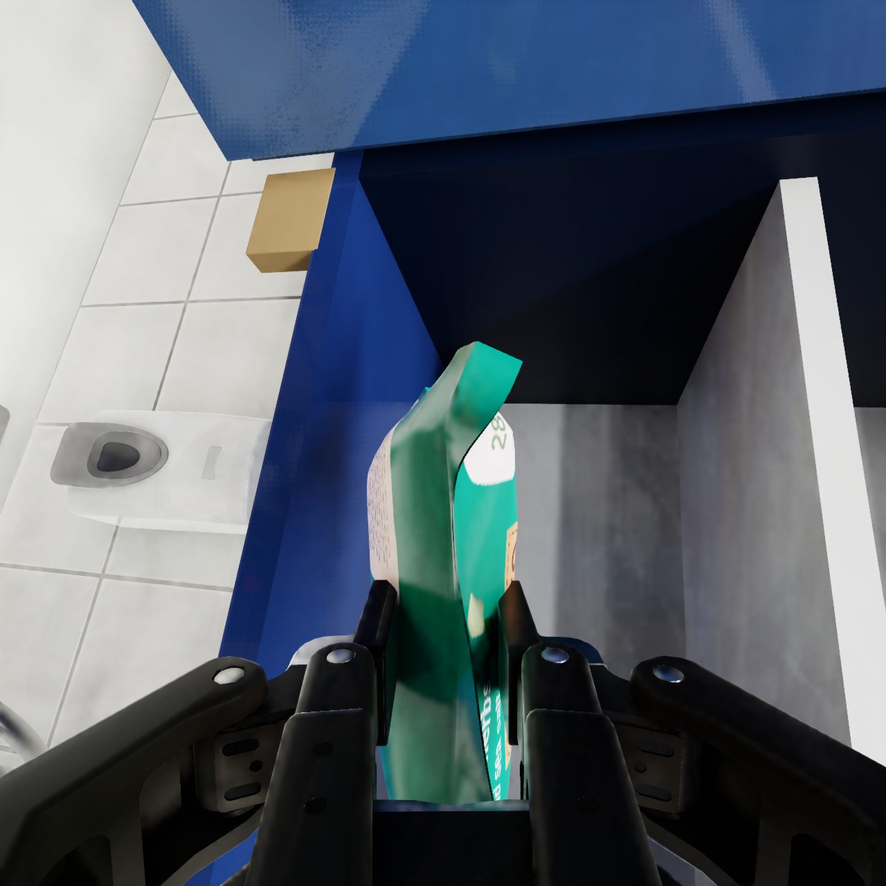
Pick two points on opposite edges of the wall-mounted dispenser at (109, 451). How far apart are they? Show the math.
Actual size: about 7.9 cm
Edge pixels: (108, 488), (110, 422)
Size in the image = sqrt((110 - 108)^2 + (488 - 422)^2) = 66 px
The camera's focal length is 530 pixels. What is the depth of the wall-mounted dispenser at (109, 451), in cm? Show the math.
Depth = focal length * actual size / size in the image = 530 * 7.9 / 66 = 63.4 cm
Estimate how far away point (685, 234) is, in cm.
33.6
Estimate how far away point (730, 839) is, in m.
0.084
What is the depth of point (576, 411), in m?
0.588
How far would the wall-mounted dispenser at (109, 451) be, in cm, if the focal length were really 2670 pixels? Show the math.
Depth = focal length * actual size / size in the image = 2670 * 7.9 / 66 = 319.6 cm
